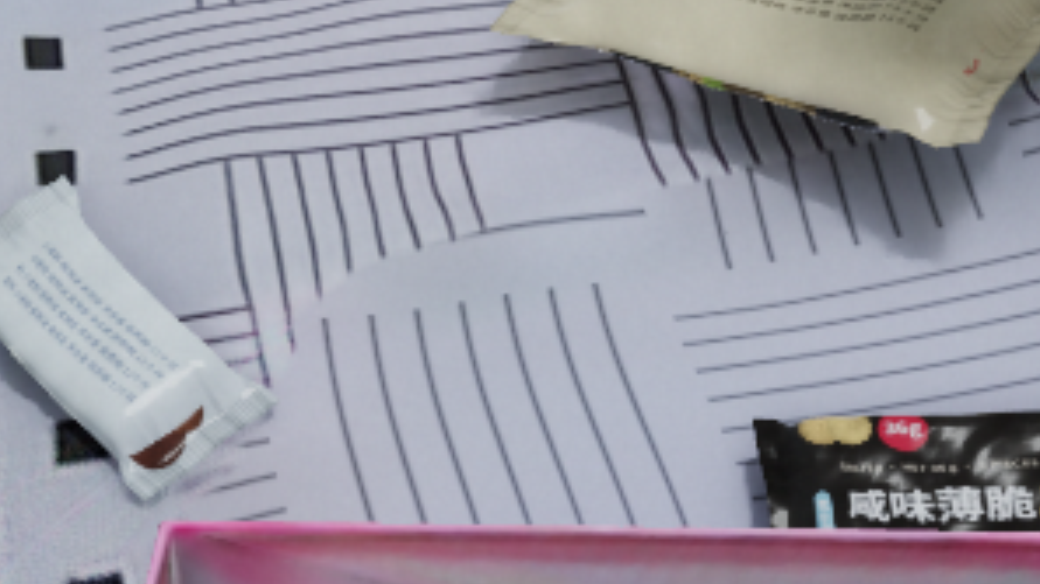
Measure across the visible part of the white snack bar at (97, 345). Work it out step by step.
True size ≈ 3.9 cm
Edges: (49, 391), (149, 296)
Size in the image = sqrt((149 - 49)^2 + (391 - 296)^2) = 138 px
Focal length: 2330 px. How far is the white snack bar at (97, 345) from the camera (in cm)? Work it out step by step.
Depth = focal length * true size / size in the image = 2330 * 3.9 / 138 = 65.8 cm
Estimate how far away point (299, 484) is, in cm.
61.5
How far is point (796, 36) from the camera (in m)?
0.691
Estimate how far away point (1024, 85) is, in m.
0.732
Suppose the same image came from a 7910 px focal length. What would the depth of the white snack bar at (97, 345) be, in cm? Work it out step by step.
Depth = focal length * true size / size in the image = 7910 * 3.9 / 138 = 223.5 cm
